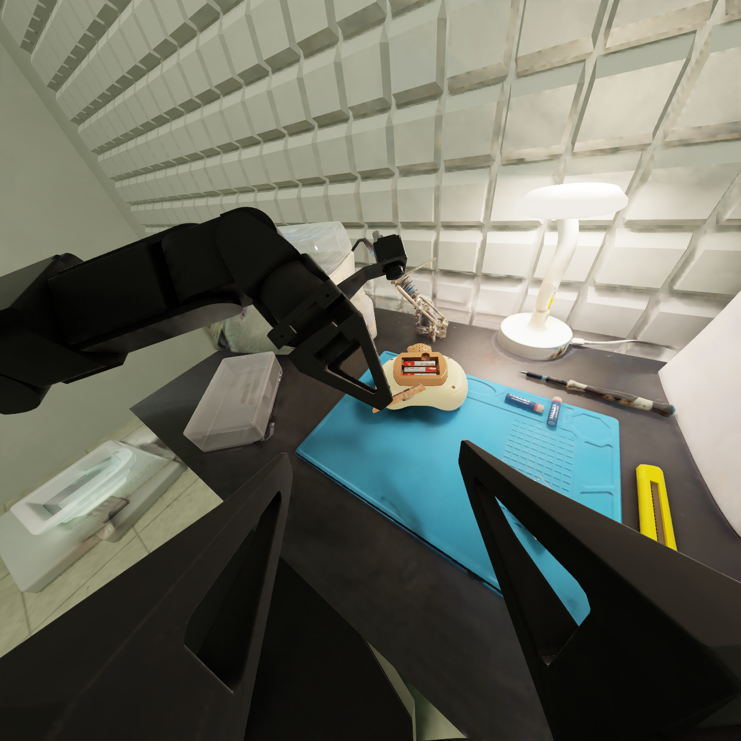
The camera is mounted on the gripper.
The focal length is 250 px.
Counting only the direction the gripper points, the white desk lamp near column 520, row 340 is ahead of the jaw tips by 26.9 cm.
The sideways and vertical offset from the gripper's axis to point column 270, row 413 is 14.3 cm to the left and 14.1 cm down.
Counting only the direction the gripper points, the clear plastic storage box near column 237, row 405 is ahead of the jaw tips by 20.8 cm.
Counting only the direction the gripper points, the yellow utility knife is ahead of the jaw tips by 5.6 cm.
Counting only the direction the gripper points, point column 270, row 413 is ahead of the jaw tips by 22.8 cm.
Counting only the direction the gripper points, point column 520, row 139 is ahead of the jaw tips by 32.9 cm.
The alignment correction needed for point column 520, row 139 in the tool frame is 20.6 cm to the right and 20.8 cm up.
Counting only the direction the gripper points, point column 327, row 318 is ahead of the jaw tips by 15.0 cm.
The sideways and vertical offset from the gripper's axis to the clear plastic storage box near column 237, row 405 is 17.6 cm to the left and 11.2 cm down.
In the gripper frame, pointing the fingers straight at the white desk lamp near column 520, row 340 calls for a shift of 24.2 cm to the right and 4.6 cm down.
